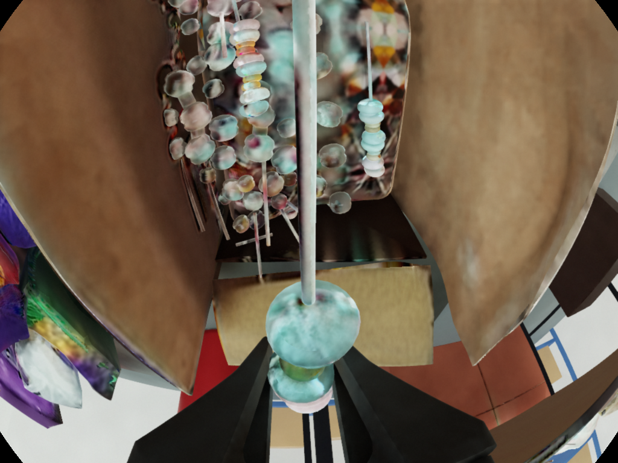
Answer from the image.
[request] What's the straight distance from pixel x=247, y=64 over to the candy skewer near x=311, y=334? Answer in centimeters.
[reply] around 20.1 cm
[request] Pixel x=280, y=91 is how far from pixel x=494, y=308? Answer in centimeters.
[reply] around 27.4 cm
[request] Depth-wise, how much farther is pixel x=247, y=64 than pixel x=560, y=103? Answer in centimeters.
[reply] around 9.1 cm
[request] From where this photo was taken, how far away is the candy skewer near x=311, y=334? Answer in centimeters.
[reply] around 6.1 cm
[request] the depth at pixel x=496, y=239? Answer in centimeters.
[reply] around 16.8 cm
[request] Estimate the distance between the camera and pixel x=273, y=44. Answer in centimeters.
[reply] around 18.8 cm
